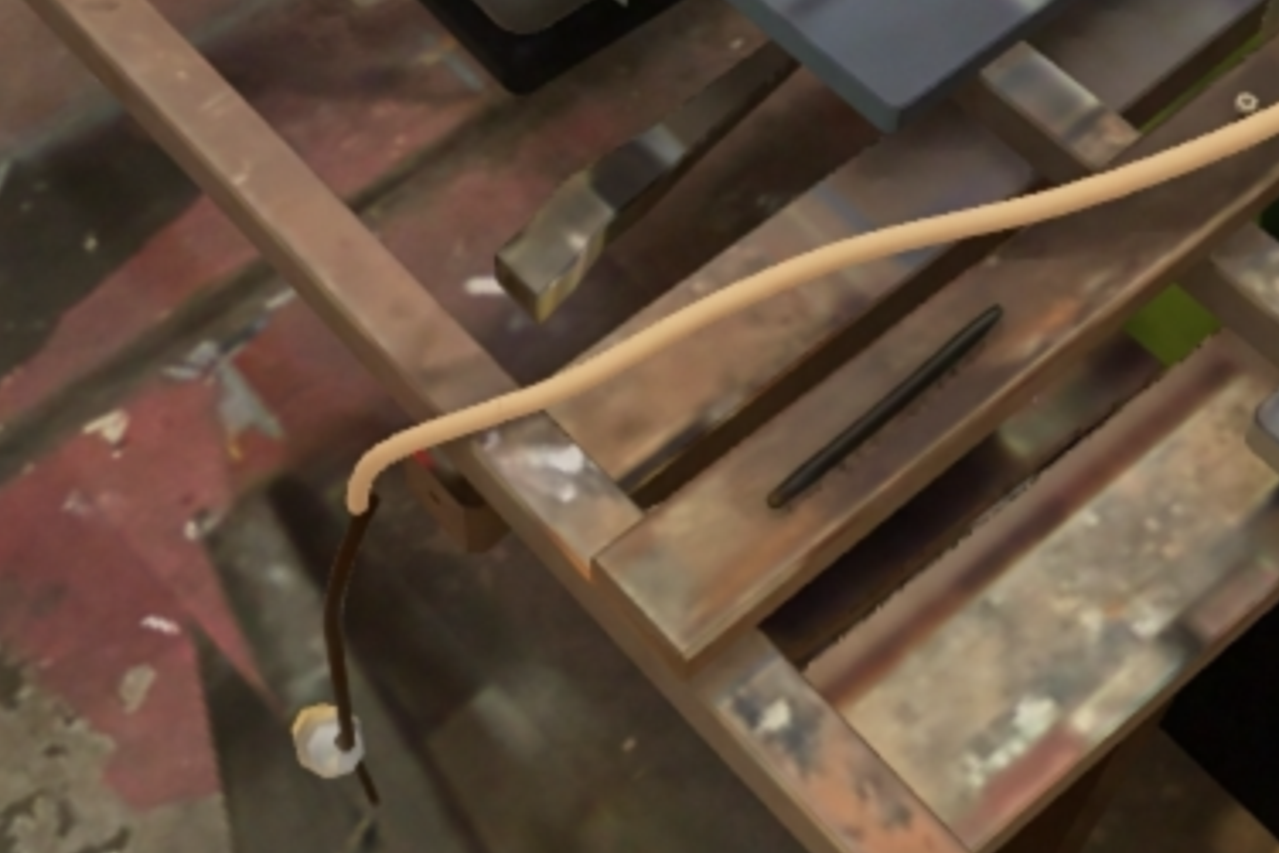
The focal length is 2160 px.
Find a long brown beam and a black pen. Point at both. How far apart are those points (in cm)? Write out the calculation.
Long brown beam: at (1123, 254), depth ~ 91.2 cm
Black pen: at (868, 431), depth ~ 85.9 cm
Difference in the image plane ~ 13.7 cm
Depth difference = 91.2 - 85.9 = 5.3 cm
Distance = sqrt(difference in the image plane**2 + depth difference**2) = sqrt(13.7**2 + 5.3**2) = 14.7 cm
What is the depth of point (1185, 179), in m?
0.933
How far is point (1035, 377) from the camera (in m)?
0.883
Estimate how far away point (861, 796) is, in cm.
81.5
